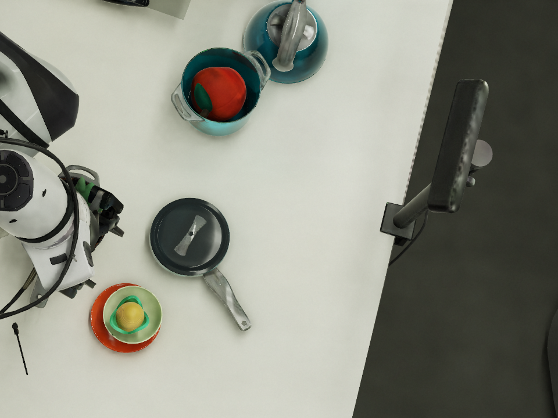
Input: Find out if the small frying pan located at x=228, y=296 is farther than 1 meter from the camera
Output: yes
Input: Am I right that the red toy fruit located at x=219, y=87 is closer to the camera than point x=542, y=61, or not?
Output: yes
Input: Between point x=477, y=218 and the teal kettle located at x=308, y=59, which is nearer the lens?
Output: Depth-wise, of the teal kettle located at x=308, y=59 and point x=477, y=218, the nearer is the teal kettle located at x=308, y=59.
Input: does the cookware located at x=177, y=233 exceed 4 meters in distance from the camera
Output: no
